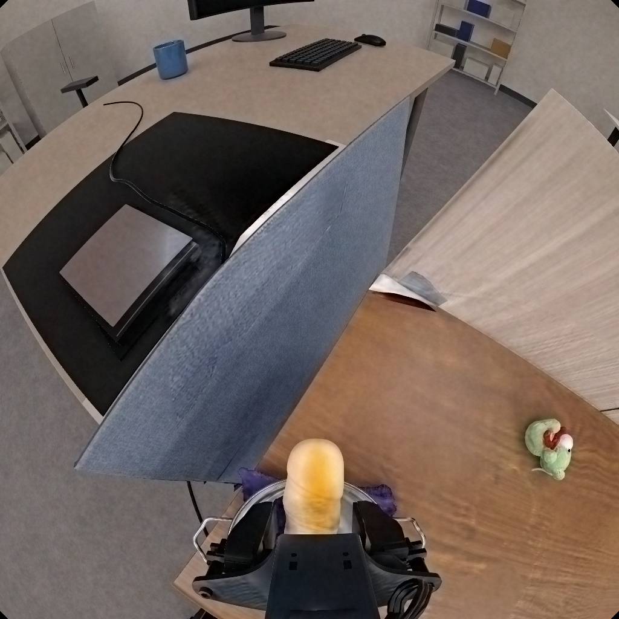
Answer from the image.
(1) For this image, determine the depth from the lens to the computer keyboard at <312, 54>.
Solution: 55.9 cm
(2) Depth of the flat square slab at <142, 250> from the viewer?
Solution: 25.3 cm
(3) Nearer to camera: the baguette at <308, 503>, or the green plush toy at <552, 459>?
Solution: the baguette
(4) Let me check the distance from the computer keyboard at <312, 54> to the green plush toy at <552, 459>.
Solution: 88.8 cm
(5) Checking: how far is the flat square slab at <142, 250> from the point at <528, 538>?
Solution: 46.2 cm
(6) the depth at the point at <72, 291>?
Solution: 23.2 cm
